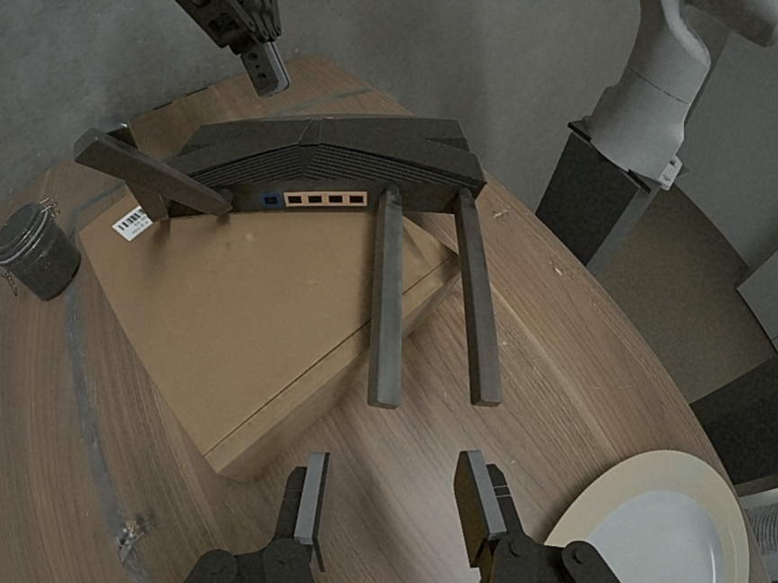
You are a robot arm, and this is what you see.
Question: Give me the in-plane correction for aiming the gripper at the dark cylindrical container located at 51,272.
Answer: 0.345 meters to the left / 0.037 meters up

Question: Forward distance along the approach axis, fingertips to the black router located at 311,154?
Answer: 0.195 meters

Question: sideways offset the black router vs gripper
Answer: 0.054 meters to the left

